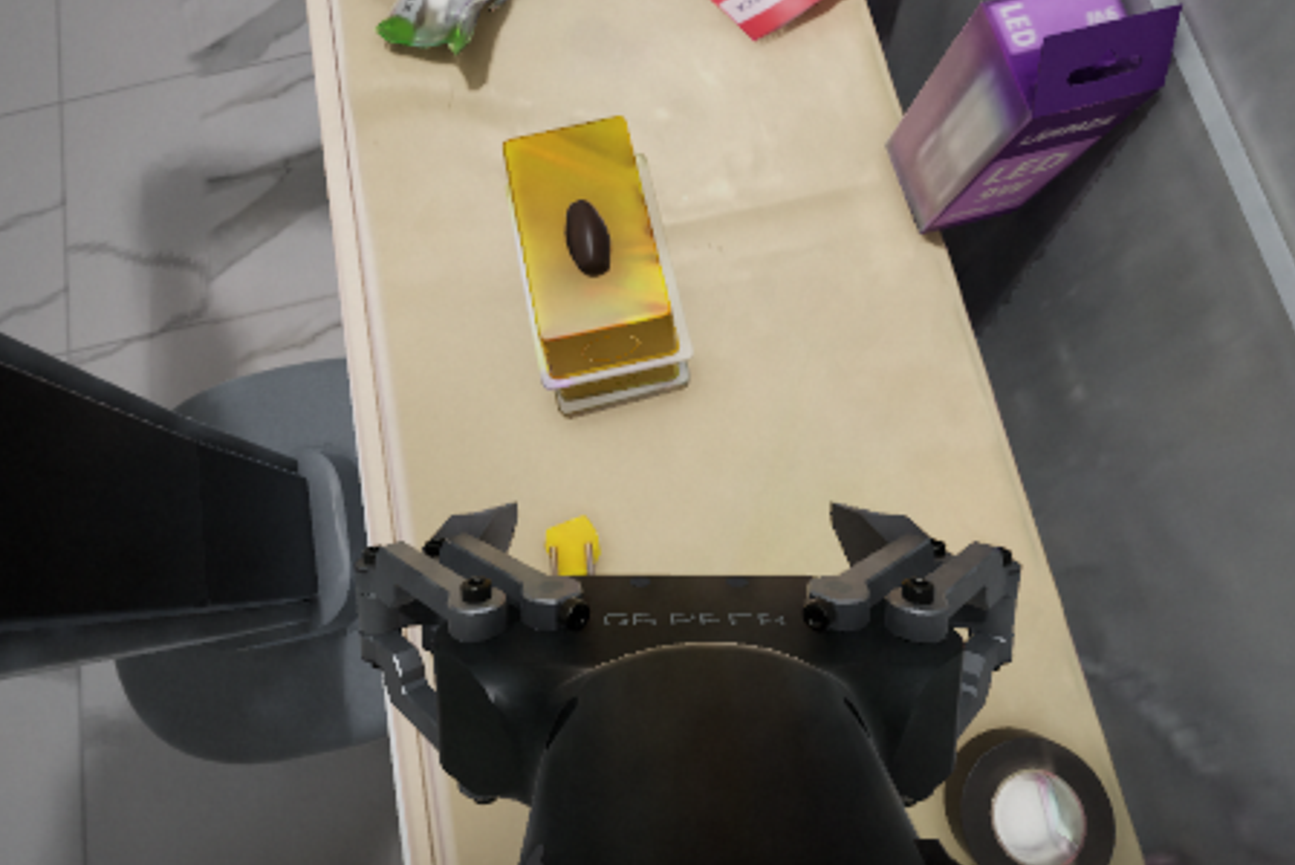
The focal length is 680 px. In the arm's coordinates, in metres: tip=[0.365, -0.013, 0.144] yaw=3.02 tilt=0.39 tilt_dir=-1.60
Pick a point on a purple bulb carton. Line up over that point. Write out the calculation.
Purple bulb carton: at (961, 148)
Where the gripper would land: (670, 514)
Gap right in the picture ≈ 0.140 m
Gap up in the picture ≈ 0.168 m
Picture right, in the arm's axes = (cos(yaw), sin(yaw)) = (cos(3.02), sin(3.02)) = (-0.993, 0.121)
Picture up, in the arm's axes = (-sin(yaw), cos(yaw)) = (-0.121, -0.993)
Move = gap right · picture right + gap up · picture up = 0.140 · (-0.993, 0.121) + 0.168 · (-0.121, -0.993) = (-0.159, -0.150) m
New position = tip + move = (0.365, -0.013) + (-0.159, -0.150) = (0.206, -0.163) m
Length of the move = √((-0.159)² + (-0.150)²) = 0.219 m
Lined up before moving (within 0.02 m)? 0.219 ≥ 0.02, so no
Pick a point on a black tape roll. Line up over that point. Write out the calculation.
Black tape roll: at (1065, 834)
Where the gripper would land: (670, 514)
Gap right in the picture ≈ 0.176 m
Gap up in the picture ≈ -0.144 m
Picture right, in the arm's axes = (cos(yaw), sin(yaw)) = (cos(3.02), sin(3.02)) = (-0.993, 0.121)
Picture up, in the arm's axes = (-sin(yaw), cos(yaw)) = (-0.121, -0.993)
Move = gap right · picture right + gap up · picture up = 0.176 · (-0.993, 0.121) + (-0.144) · (-0.121, -0.993) = (-0.157, 0.164) m
New position = tip + move = (0.365, -0.013) + (-0.157, 0.164) = (0.208, 0.151) m
Length of the move = √((-0.157)² + 0.164²) = 0.227 m
Lined up before moving (within 0.02 m)? 0.227 ≥ 0.02, so no
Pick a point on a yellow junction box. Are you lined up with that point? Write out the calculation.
Yellow junction box: at (617, 305)
Where the gripper would land: (670, 514)
Gap right in the picture ≈ -0.021 m
Gap up in the picture ≈ 0.077 m
Picture right, in the arm's axes = (cos(yaw), sin(yaw)) = (cos(3.02), sin(3.02)) = (-0.993, 0.121)
Picture up, in the arm's axes = (-sin(yaw), cos(yaw)) = (-0.121, -0.993)
Move = gap right · picture right + gap up · picture up = -0.021 · (-0.993, 0.121) + 0.077 · (-0.121, -0.993) = (0.012, -0.079) m
New position = tip + move = (0.365, -0.013) + (0.012, -0.079) = (0.377, -0.092) m
Length of the move = √(0.012² + (-0.079)²) = 0.080 m
Lined up (within 0.02 m)? 0.080 ≥ 0.02, so no
